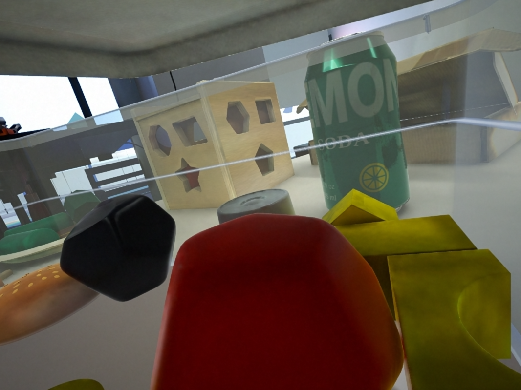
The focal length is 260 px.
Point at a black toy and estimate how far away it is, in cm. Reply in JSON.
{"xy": [107, 255], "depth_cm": 13.4}
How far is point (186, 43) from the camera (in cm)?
14.6
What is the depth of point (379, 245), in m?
0.097
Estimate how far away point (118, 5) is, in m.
0.086
